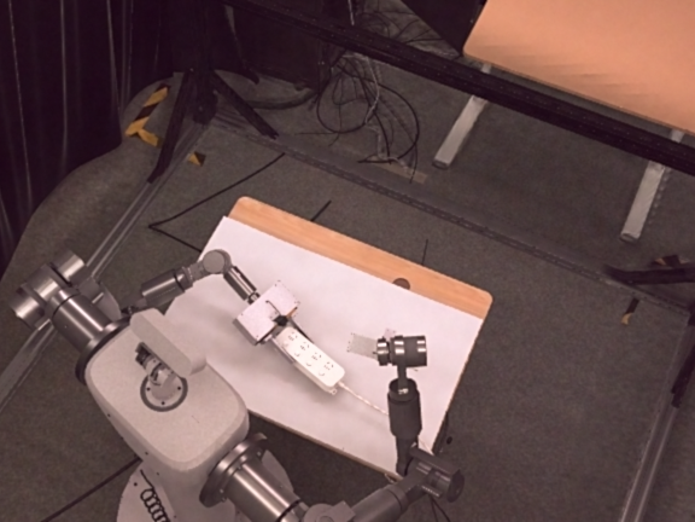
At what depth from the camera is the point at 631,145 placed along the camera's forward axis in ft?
8.849

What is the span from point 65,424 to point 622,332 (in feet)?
6.403

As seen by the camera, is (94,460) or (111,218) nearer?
(94,460)

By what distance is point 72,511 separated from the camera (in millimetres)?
2783

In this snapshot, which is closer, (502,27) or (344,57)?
(502,27)

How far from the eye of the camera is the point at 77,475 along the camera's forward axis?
2.841 metres

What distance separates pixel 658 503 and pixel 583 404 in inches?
15.18

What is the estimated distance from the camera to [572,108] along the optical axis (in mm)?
2711

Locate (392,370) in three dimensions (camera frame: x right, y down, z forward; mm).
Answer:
(120, 291, 2378)

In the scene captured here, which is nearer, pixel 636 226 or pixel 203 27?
pixel 203 27

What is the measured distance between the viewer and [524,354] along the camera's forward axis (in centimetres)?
313.6

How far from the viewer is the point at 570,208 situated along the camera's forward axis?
3.458 metres

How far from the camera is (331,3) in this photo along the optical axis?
3.802 meters

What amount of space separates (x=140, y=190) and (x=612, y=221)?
1799 millimetres

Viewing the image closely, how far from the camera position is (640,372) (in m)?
3.124

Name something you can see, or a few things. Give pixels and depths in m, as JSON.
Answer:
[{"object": "white power strip", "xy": [301, 347], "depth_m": 2.329}]

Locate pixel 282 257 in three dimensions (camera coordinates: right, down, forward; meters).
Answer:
(-0.184, -0.009, 2.534)

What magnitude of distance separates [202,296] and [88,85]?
1076 mm
